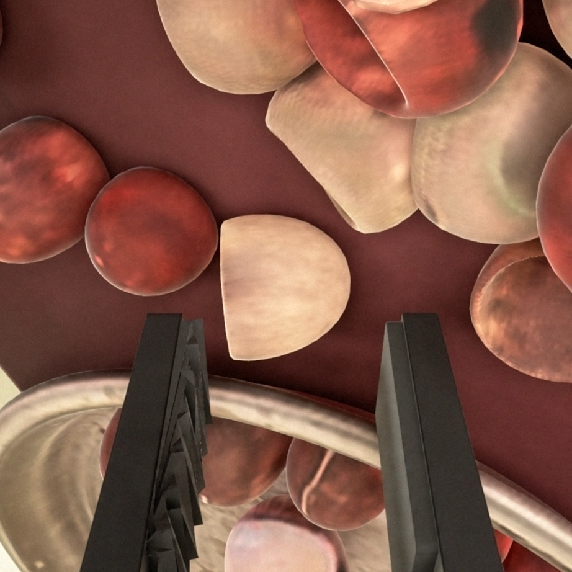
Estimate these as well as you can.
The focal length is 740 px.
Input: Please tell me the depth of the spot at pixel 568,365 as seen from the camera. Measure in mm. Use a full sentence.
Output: Seen from the camera, the spot at pixel 568,365 lies at a depth of 135 millimeters.
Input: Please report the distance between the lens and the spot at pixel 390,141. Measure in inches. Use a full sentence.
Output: Looking through the camera, the spot at pixel 390,141 is about 4.5 inches away.
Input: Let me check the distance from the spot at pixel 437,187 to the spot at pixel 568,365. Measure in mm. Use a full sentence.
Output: Going straight from the spot at pixel 437,187 to the spot at pixel 568,365 covers 48 millimeters.
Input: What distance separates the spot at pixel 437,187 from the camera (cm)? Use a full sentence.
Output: Along the camera's viewing axis, the spot at pixel 437,187 is 11.1 centimeters out.
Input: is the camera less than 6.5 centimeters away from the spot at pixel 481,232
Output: no
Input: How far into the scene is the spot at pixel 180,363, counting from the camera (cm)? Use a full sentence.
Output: Seen from the camera, the spot at pixel 180,363 lies at a depth of 12.5 centimeters.
